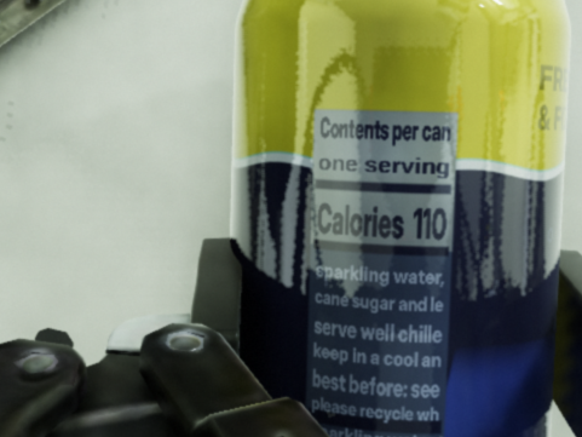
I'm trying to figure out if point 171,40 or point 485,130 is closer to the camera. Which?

point 485,130

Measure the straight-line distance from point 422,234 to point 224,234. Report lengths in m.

0.090 m

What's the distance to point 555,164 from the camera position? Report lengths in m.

0.141 m

